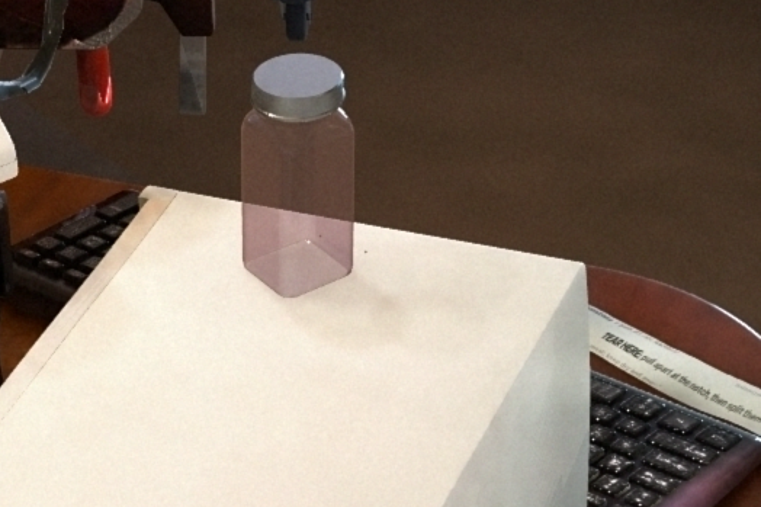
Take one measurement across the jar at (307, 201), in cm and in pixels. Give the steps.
Actual span ≈ 5.4 cm
Endpoints: (241, 201), (353, 201)
Span in the image = 353 − 241 = 112 px
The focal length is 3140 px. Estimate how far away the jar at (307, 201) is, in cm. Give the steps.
Distance from the camera = focal length × actual span / span in the image = 3140 × 5.4 / 112 = 151.4 cm
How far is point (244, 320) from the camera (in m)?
1.46
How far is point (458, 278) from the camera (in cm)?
148.0
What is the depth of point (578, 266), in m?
1.48
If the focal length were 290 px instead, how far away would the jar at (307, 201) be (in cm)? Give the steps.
Distance from the camera = focal length × actual span / span in the image = 290 × 5.4 / 112 = 14.0 cm
